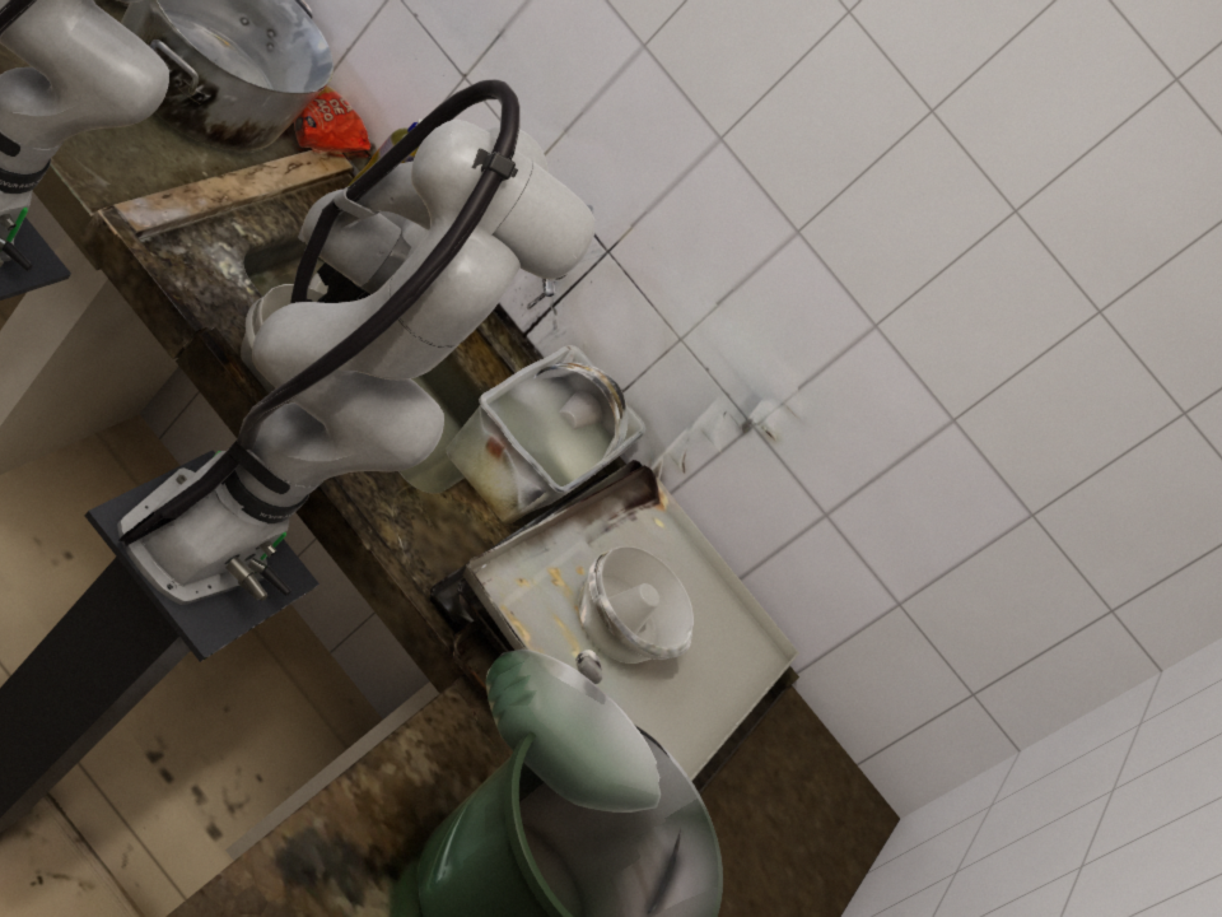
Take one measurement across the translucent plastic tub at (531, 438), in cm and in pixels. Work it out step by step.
Physical size ~ 20.5 cm
Opposite edges: (499, 383), (581, 482)
Size in pixels = sqrt((581 - 499)**2 + (482 - 383)**2) = 129 px
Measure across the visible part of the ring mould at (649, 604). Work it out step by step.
Physical size ~ 18.9 cm
Opposite edges: (608, 552), (686, 650)
Size in pixels = sqrt((686 - 608)**2 + (650 - 552)**2) = 125 px
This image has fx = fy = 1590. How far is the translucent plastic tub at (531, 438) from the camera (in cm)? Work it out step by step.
Distance from the camera = focal length * physical size / size in pixels = 1590 * 20.5 / 129 = 252.7 cm
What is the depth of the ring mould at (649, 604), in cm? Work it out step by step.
Distance from the camera = focal length * physical size / size in pixels = 1590 * 18.9 / 125 = 240.4 cm
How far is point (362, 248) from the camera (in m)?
2.099
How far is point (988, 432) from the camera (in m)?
2.456
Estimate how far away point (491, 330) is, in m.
2.807
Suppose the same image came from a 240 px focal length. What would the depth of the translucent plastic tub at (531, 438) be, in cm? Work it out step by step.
Distance from the camera = focal length * physical size / size in pixels = 240 * 20.5 / 129 = 38.1 cm
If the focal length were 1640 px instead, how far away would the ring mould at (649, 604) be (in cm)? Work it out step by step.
Distance from the camera = focal length * physical size / size in pixels = 1640 * 18.9 / 125 = 248.0 cm
